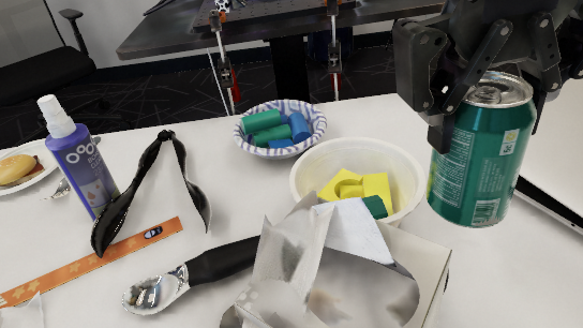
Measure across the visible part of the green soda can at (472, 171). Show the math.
Actual size ≈ 12.7 cm
Edge pixels: (456, 225), (503, 72)
Apparent size = √((503 − 456)² + (225 − 72)²) = 160 px
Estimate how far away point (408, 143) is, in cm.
56.0
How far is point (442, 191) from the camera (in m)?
0.303
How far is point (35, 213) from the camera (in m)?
0.553
